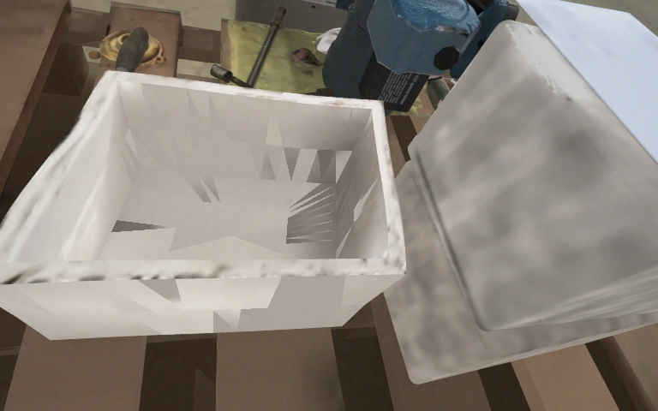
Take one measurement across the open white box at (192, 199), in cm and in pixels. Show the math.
Real span: about 24.9 cm
Edge pixels: (10, 208), (397, 191)
Apparent span = sqrt((397 - 10)^2 + (208 - 191)^2) = 387 px
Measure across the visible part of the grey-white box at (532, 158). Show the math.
Real span: about 19.3 cm
Edge pixels: (485, 41), (597, 319)
Apparent span = sqrt((597 - 485)^2 + (319 - 41)^2) = 300 px
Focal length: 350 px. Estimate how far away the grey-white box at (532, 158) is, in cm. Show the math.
Depth = focal length * real span / apparent span = 350 * 19.3 / 300 = 22.5 cm
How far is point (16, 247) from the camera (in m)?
0.20
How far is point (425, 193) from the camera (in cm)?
28.8
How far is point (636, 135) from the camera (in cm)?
17.1
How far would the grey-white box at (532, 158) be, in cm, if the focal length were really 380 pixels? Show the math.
Depth = focal length * real span / apparent span = 380 * 19.3 / 300 = 24.4 cm
